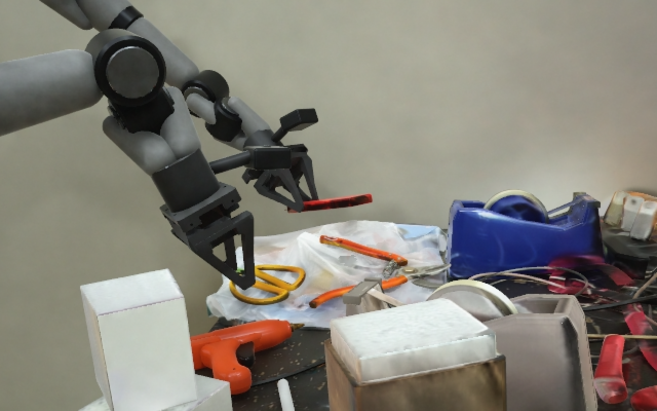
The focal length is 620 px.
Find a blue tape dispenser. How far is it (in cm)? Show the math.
Position in the image: (494, 239)
Edge pixels: (446, 236), (600, 222)
Apparent span = sqrt((600 - 446)^2 + (236 - 222)^2) = 155 px
Physical span ≈ 20.3 cm
Depth = focal length * physical span / apparent span = 620 * 20.3 / 155 = 81.2 cm
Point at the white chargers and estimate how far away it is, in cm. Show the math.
Position in the image: (630, 212)
Edge pixels: (625, 231), (639, 196)
Apparent span = sqrt((639 - 625)^2 + (231 - 196)^2) = 38 px
Physical span ≈ 5.4 cm
Depth = focal length * physical span / apparent span = 620 * 5.4 / 38 = 88.1 cm
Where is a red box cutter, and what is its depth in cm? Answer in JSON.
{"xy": [354, 199], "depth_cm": 86.8}
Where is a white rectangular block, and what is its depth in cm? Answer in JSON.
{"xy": [140, 337], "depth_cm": 42.6}
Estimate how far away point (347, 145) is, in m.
1.14
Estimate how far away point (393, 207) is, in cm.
114.9
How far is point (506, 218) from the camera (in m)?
0.84
